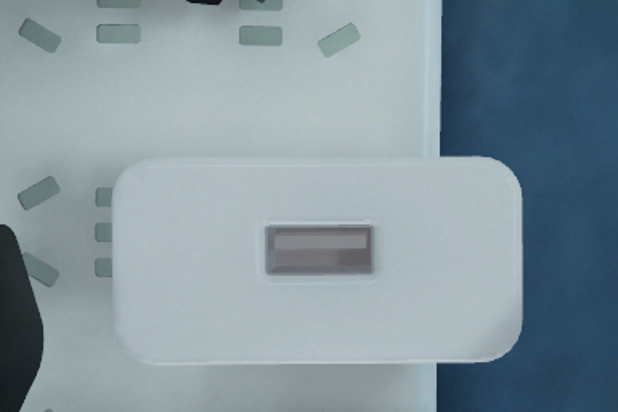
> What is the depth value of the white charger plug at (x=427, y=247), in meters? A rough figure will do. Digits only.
0.10
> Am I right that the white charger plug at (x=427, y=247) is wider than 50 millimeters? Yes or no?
no
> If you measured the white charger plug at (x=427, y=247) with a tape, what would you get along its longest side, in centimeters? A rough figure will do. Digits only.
5
